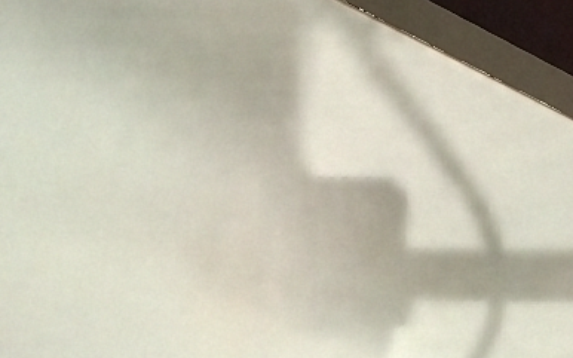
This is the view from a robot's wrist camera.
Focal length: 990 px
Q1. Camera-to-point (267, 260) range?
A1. 225 millimeters

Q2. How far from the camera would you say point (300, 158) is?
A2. 209 millimeters

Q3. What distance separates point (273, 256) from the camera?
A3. 224 millimeters

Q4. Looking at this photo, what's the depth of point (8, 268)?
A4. 227 millimeters

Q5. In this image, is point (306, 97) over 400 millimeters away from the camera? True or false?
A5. false

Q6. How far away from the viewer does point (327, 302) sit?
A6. 232 millimeters

